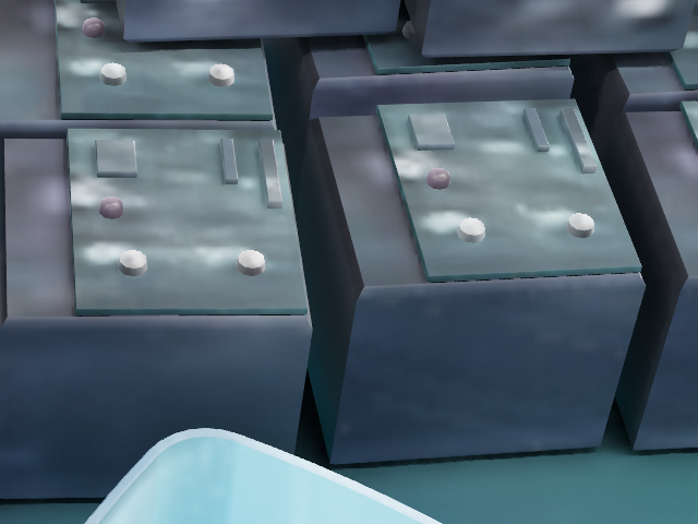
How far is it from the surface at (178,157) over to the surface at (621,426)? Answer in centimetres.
12.6

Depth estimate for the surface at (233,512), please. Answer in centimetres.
44.2

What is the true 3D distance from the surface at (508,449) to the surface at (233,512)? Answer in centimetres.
9.8

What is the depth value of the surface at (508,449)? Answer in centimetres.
51.9

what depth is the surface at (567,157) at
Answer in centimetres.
51.1

